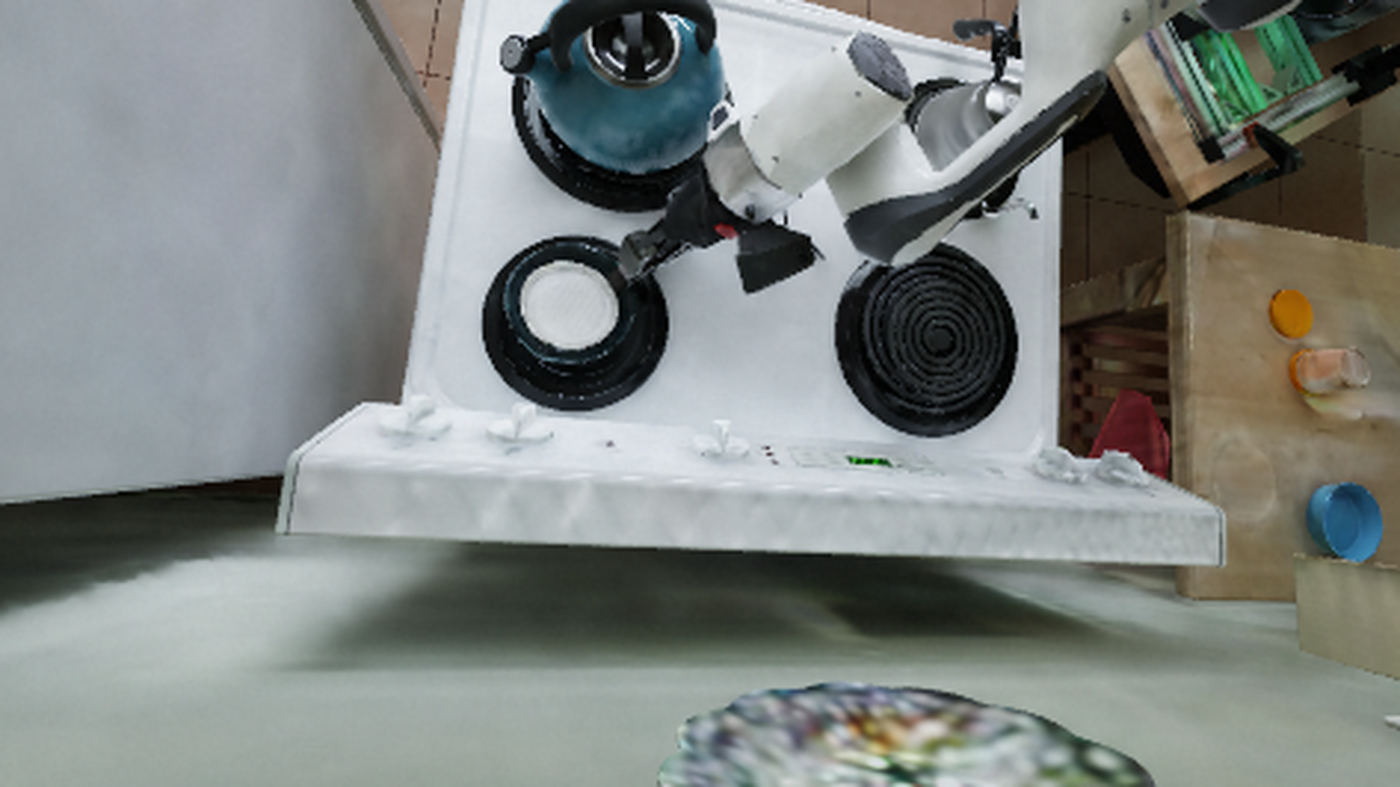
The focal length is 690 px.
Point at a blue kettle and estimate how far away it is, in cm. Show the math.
Location: (596, 119)
Edges: (555, 132), (711, 5)
Apparent size = √((711 - 555)² + (132 - 5)²) = 201 px
Actual size ≈ 19.9 cm
Distance from the camera = focal length · actual size / apparent size = 690 · 19.9 / 201 = 68.3 cm
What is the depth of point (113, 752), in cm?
32.8
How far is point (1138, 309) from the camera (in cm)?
111.3
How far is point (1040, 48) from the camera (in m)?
0.58
